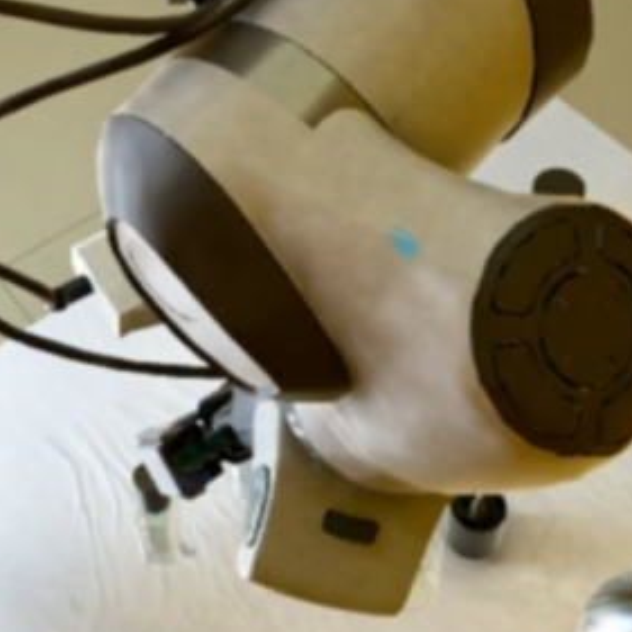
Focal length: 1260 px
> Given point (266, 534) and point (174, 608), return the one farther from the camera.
It's point (174, 608).
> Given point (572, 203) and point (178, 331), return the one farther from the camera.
It's point (178, 331).
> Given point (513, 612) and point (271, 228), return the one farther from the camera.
It's point (513, 612).
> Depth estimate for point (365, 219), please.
Estimated at 34.8 cm.
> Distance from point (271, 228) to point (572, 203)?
Close to 8.2 cm.
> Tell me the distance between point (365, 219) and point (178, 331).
My estimate is 9.2 cm.
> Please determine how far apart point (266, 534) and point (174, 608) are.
About 29.1 cm, straight-line.
